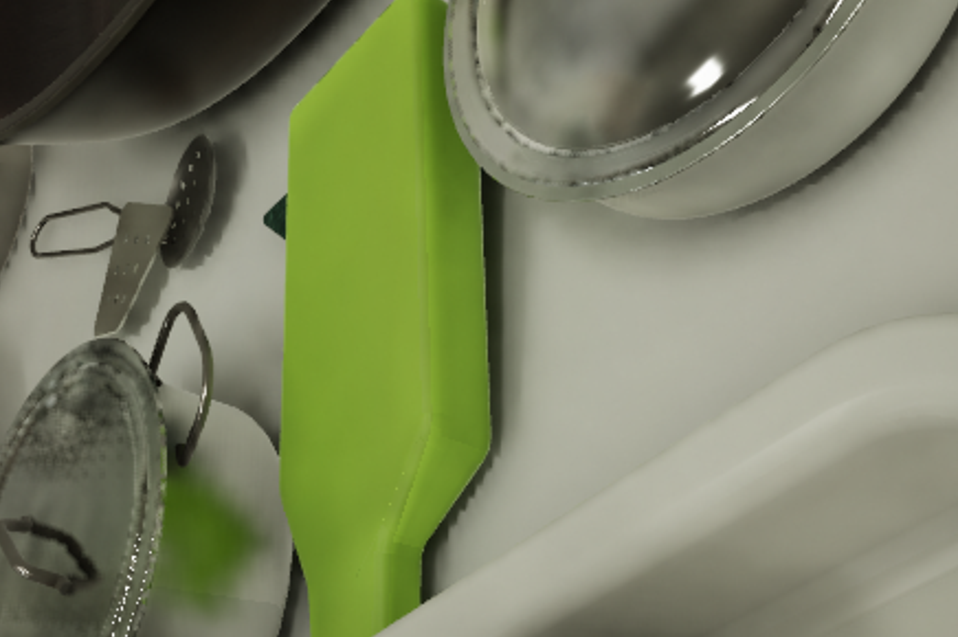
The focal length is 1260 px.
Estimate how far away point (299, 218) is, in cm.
26.1
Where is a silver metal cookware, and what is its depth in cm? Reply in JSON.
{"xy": [56, 473], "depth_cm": 28.6}
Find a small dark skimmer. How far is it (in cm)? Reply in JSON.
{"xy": [203, 176], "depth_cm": 36.2}
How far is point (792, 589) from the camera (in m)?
0.17
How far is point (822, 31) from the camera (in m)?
0.17
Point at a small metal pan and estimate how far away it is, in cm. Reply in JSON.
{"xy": [787, 150], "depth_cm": 18.7}
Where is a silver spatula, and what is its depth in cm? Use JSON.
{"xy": [157, 222], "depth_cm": 36.4}
